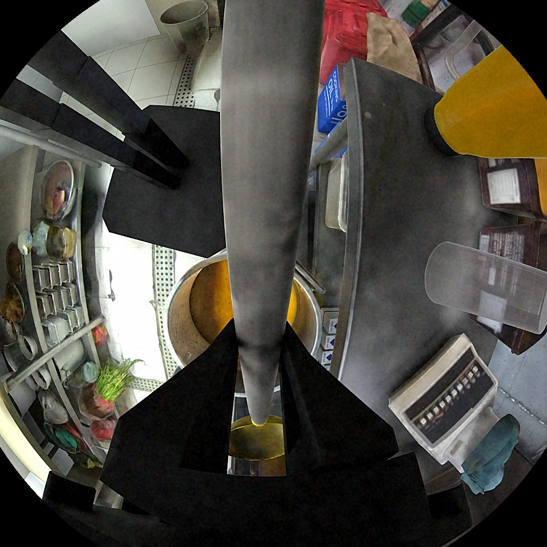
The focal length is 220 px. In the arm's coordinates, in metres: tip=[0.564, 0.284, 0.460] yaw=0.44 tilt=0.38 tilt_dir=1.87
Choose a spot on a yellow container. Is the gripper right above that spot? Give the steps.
Yellow container: at (467, 127)
Where the gripper would land: (254, 254)
Gap right in the picture ≈ 0.218 m
Gap up in the picture ≈ 0.188 m
Picture right, in the arm's axes = (cos(yaw), sin(yaw)) = (cos(0.44), sin(0.44)) = (0.905, 0.426)
Picture up, in the arm's axes = (-sin(yaw), cos(yaw)) = (-0.426, 0.905)
Move = gap right * picture right + gap up * picture up = 0.218 * (0.905, 0.426) + 0.188 * (-0.426, 0.905) = (0.117, 0.263) m
Goal = tip + move = (0.564, 0.284) + (0.117, 0.263) = (0.681, 0.547) m
Length of the move = sqrt(0.117^2 + 0.263^2) = 0.288 m
Lined up (within 0.02 m)? 0.288 >= 0.02, so no
